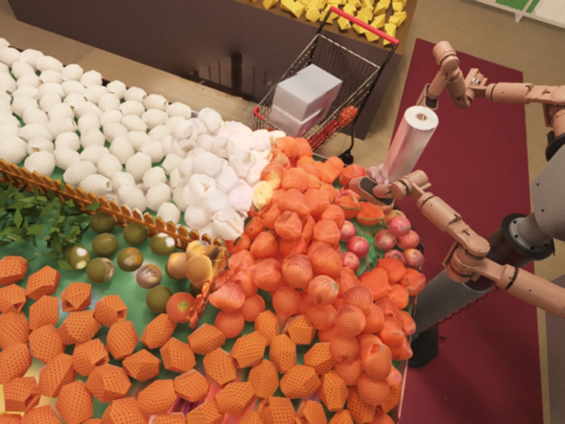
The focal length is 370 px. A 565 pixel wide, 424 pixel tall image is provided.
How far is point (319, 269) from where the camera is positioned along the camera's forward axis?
1100 mm

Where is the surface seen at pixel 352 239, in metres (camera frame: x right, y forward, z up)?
(0.253, 1.319, -0.099)

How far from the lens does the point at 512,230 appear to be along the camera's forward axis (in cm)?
127.9

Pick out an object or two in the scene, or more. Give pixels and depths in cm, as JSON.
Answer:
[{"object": "white box", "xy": [283, 121], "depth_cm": 227.5}, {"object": "netted apple", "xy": [332, 210], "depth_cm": 128.6}, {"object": "netted fruit", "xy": [216, 149], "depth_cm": 143.6}]

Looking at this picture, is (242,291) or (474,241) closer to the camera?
(474,241)

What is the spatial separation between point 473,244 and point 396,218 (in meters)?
0.400

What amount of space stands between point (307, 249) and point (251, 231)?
0.196 meters

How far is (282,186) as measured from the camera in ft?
4.188

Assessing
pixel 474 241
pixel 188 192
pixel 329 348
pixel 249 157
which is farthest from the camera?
pixel 249 157

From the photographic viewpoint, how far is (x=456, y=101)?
151.1cm

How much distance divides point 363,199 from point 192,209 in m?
0.675

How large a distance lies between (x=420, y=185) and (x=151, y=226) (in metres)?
0.860

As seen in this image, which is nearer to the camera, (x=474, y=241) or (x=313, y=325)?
(x=474, y=241)

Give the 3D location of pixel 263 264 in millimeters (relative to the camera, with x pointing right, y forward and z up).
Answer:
(-57, 1110, -160)

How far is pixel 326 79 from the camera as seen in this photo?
7.390 feet

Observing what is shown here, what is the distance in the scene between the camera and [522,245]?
4.093ft

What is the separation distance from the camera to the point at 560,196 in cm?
104.3

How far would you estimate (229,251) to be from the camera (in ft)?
4.033
